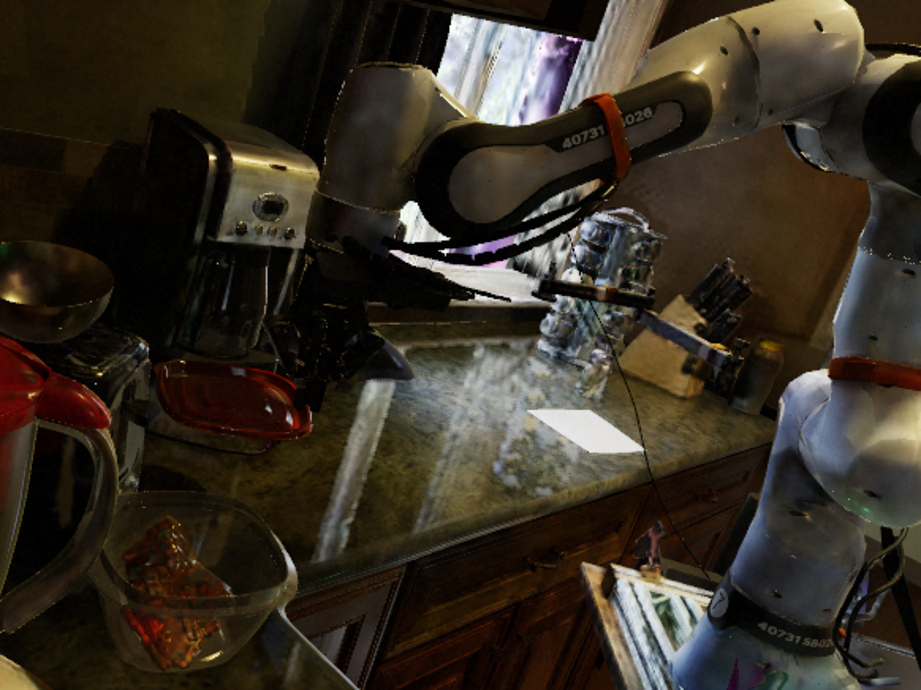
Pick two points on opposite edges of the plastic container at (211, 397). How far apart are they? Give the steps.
Real span ≈ 15.8 cm
Edges: (156, 391), (309, 410)
Apparent span = sqrt((309 - 156)^2 + (410 - 391)^2) = 154 px
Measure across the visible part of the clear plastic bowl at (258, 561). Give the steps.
Real span ≈ 16.3 cm
Edges: (90, 581), (297, 581)
Apparent span = 297 - 90 = 207 px
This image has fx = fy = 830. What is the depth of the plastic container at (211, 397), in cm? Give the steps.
Distance = focal length * real span / apparent span = 830 * 15.8 / 154 = 85.2 cm
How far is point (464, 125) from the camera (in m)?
0.685
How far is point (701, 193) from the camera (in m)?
2.062
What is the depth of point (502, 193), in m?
0.682
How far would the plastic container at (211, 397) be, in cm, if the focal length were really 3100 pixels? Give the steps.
Distance = focal length * real span / apparent span = 3100 * 15.8 / 154 = 318.1 cm
